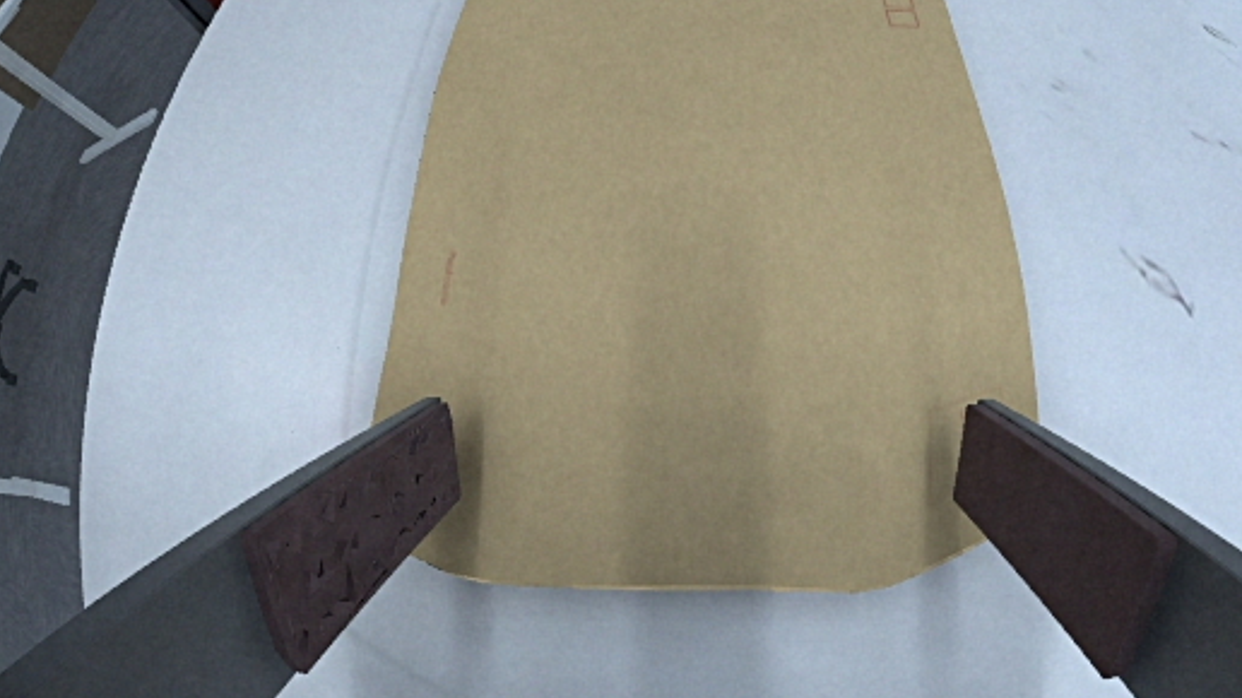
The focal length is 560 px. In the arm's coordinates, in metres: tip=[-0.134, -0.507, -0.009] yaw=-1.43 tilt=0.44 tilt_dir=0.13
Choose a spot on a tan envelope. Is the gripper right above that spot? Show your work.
Tan envelope: pixel (658, 282)
Spot straight below the gripper: (709, 461)
Offset right in the picture ≈ -0.011 m
Offset up in the picture ≈ 0.040 m
Picture right, in the arm's axes = (cos(yaw), sin(yaw)) = (cos(-1.43), sin(-1.43)) = (0.140, -0.990)
Picture up, in the arm's axes = (-sin(yaw), cos(yaw)) = (0.990, 0.140)
Move = offset right * picture right + offset up * picture up = -0.011 * (0.140, -0.990) + 0.040 * (0.990, 0.140) = (0.038, 0.016) m
New position = tip + move = (-0.134, -0.507) + (0.038, 0.016) = (-0.096, -0.491) m
Length of the move = sqrt(0.038^2 + 0.016^2) = 0.041 m
Lined up (within 0.02 m)? 0.041 >= 0.02, so no
